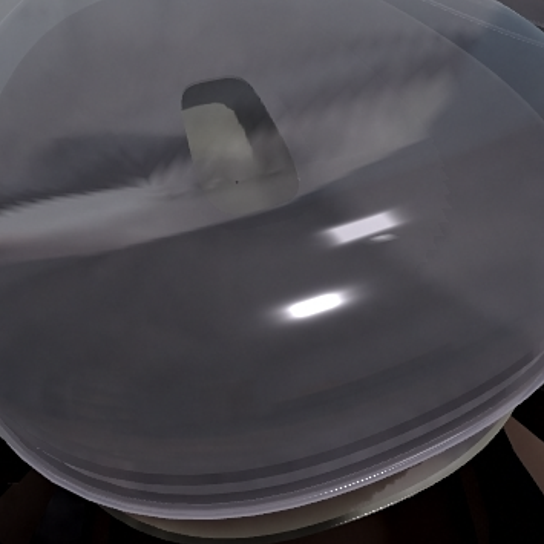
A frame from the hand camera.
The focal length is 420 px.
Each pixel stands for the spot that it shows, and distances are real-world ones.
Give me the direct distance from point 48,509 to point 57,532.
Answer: 6 mm
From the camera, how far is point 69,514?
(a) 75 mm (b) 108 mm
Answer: (a) 75 mm
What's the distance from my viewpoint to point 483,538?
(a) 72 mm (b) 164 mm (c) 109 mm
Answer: (a) 72 mm
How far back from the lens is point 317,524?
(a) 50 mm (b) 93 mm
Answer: (a) 50 mm
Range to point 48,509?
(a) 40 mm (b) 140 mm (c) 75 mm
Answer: (c) 75 mm
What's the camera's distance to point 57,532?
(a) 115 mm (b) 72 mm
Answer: (b) 72 mm
